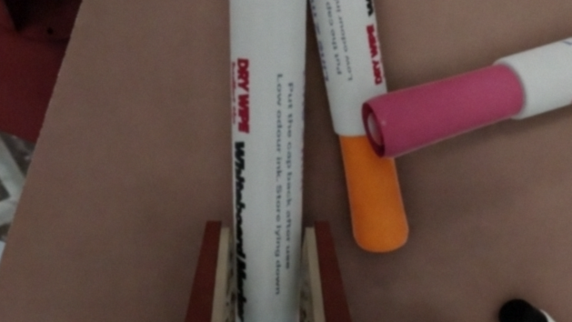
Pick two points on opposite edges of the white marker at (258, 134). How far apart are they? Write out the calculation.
Real size ≈ 1.6 cm
Endpoints: (232, 134), (302, 134)
Apparent size = 302 − 232 = 70 px
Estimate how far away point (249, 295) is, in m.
0.108
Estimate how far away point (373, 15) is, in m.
0.119
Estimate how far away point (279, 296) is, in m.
0.107
